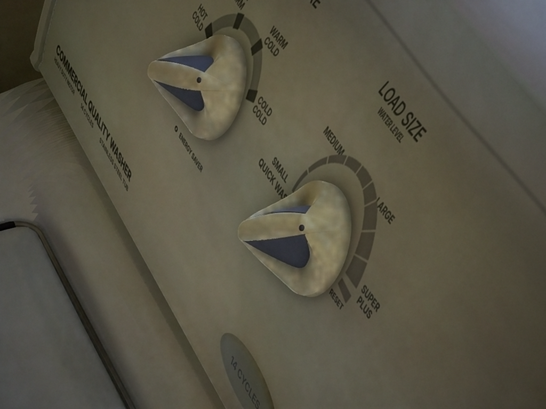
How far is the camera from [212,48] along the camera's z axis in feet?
2.463

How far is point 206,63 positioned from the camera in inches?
29.12

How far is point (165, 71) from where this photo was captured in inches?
29.32

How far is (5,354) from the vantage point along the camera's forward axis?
78.7 cm

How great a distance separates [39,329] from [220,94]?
134 mm

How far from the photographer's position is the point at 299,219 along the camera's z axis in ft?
2.177

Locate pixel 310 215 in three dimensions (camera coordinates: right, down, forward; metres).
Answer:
(0.012, 0.004, 0.663)

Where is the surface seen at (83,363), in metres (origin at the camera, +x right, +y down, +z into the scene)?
(-0.073, 0.062, 0.784)

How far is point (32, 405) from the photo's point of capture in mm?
765

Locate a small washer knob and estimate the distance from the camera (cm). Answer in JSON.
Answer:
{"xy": [311, 256], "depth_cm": 66.8}

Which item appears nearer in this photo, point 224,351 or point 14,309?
point 224,351

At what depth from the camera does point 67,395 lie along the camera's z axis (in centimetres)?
76.9

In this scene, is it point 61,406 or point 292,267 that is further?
point 61,406

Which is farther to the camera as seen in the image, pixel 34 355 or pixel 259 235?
pixel 34 355

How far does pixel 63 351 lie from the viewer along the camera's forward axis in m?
0.789

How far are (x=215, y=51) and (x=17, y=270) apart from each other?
0.470ft

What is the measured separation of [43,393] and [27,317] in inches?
1.79
